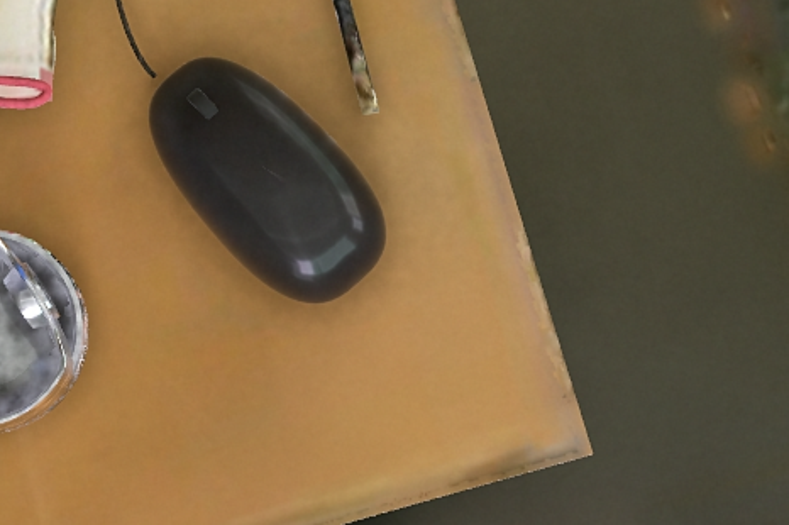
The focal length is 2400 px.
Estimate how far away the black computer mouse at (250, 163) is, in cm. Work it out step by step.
Real size: about 11.0 cm
Endpoints: (166, 79), (363, 277)
Size in the image = sqrt((363 - 166)^2 + (277 - 79)^2) = 279 px
Depth = focal length * real size / size in the image = 2400 * 11.0 / 279 = 94.6 cm
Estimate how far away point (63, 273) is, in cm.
93.3
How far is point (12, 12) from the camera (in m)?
0.95
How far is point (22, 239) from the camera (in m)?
0.94
